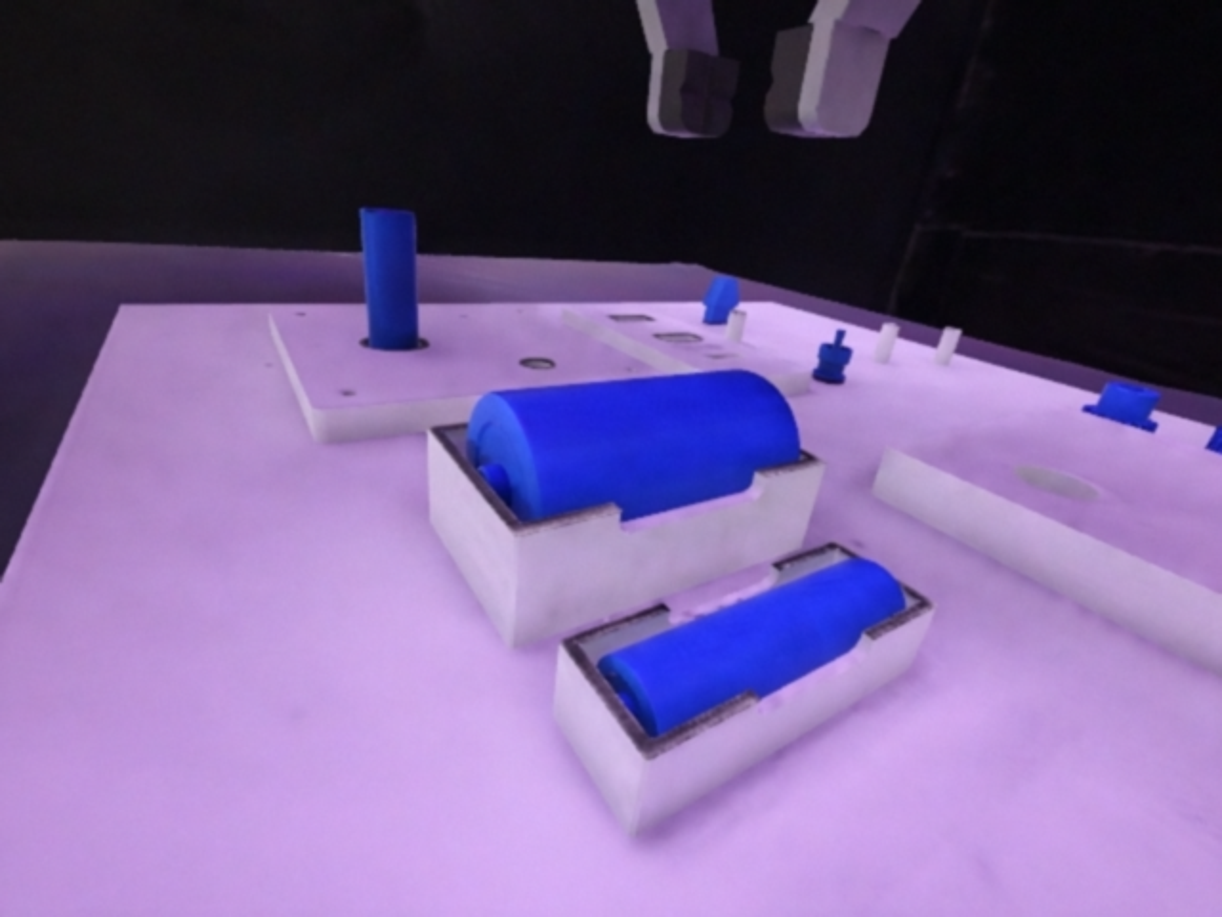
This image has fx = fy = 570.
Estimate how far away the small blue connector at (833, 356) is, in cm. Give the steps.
Real size ≈ 2.3 cm
Edges: (827, 383), (841, 328)
Size in pixels = √((841 - 827)² + (383 - 328)²) = 57 px
Depth = focal length · real size / size in pixels = 570 · 2.3 / 57 = 23.0 cm
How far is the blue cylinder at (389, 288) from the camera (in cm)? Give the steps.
Real size ≈ 4.2 cm
Edges: (387, 210), (392, 349)
Size in pixels = √((392 - 387)² + (349 - 210)²) = 139 px
Depth = focal length · real size / size in pixels = 570 · 4.2 / 139 = 17.2 cm
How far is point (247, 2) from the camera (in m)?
0.760
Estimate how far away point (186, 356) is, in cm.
18.4
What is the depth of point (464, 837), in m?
0.060
